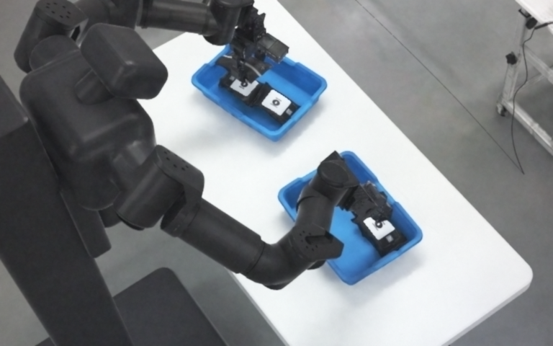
Input: Estimate the distance that separates the spot at pixel (x=417, y=58) and the spot at pixel (x=228, y=92).
(a) 0.65m (b) 0.34m (c) 1.24m (d) 0.18m
Output: (c) 1.24m
Input: Tell me the distance between the spot at pixel (x=370, y=3) and the black packet near (x=253, y=72).
(a) 1.45m (b) 2.85m
Output: (a) 1.45m
Input: What's nearer the camera in this picture, the spot at pixel (x=410, y=128) or the black packet near (x=253, y=72)?
(a) the spot at pixel (x=410, y=128) (b) the black packet near (x=253, y=72)
Output: (b) the black packet near (x=253, y=72)
Input: Would you say the spot at pixel (x=370, y=3) sits under 2m away from the camera?
(a) No (b) Yes
Output: (a) No
Input: What distance separates the spot at pixel (x=417, y=58) from the camera?
(a) 3.64m (b) 2.04m
Output: (a) 3.64m
Input: the depth at the spot at pixel (x=85, y=234)?
(a) 1.00m (b) 1.85m (c) 3.43m
Output: (b) 1.85m
Input: Compare the depth of the spot at pixel (x=228, y=92) and the spot at pixel (x=353, y=337); which is closer to the camera?
(a) the spot at pixel (x=353, y=337) (b) the spot at pixel (x=228, y=92)
Output: (a) the spot at pixel (x=353, y=337)
